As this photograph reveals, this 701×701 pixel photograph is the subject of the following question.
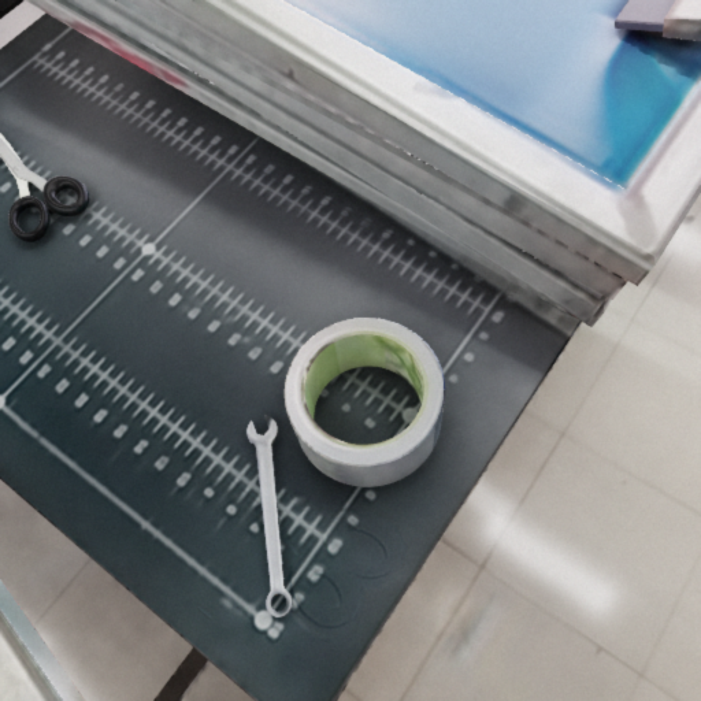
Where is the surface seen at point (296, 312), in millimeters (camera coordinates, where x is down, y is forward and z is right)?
(-28, 500, -40)

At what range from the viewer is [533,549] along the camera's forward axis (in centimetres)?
119.9

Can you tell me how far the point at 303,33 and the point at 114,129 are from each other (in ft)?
0.796

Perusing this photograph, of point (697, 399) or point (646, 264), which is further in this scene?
point (697, 399)

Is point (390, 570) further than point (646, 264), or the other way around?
point (390, 570)

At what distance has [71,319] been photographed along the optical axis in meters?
0.511

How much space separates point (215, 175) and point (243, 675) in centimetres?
38.2

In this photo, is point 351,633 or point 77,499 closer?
point 351,633

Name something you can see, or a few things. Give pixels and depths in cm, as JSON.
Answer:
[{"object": "black handled scissors", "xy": [6, 154], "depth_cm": 58.5}, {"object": "tape roll", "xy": [415, 441], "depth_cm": 39.8}, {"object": "silver wrench", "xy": [259, 440], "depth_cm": 45.2}]

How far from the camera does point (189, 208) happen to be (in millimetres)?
551

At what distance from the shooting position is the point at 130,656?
1.167 metres

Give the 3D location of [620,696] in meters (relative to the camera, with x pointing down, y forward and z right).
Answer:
(0.560, 1.088, 0.438)

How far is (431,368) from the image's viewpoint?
1.371ft

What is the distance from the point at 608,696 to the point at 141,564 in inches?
37.86

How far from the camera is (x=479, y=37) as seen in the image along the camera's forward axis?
0.473m

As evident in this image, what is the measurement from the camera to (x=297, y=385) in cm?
41.9

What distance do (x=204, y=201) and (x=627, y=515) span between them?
1.001 m

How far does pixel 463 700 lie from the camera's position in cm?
110.1
